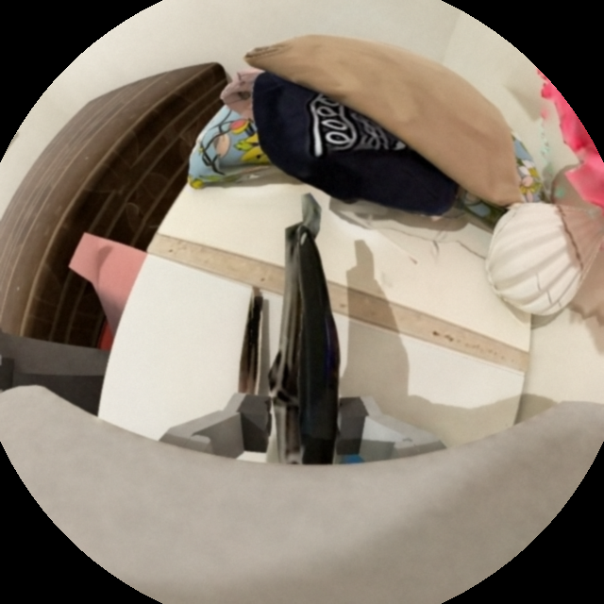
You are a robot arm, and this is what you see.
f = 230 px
Please tell me whether the tweezers at pixel (x=254, y=330) or the spot at pixel (x=313, y=312) is farther from the camera.
The tweezers at pixel (x=254, y=330)
In this picture, how far from the camera is the spot at pixel (x=244, y=357)?
12.5cm
depth of the spot at pixel (x=205, y=139)
13.3cm
Which is closest to the camera between the white ribbed vase at pixel (x=528, y=279) and the spot at pixel (x=321, y=75)?
The spot at pixel (x=321, y=75)
What distance is the beige folded cloth at pixel (x=390, y=81) from the camera at?
7.4cm
Is the spot at pixel (x=338, y=384) more in the foreground than the spot at pixel (x=138, y=179)?
Yes
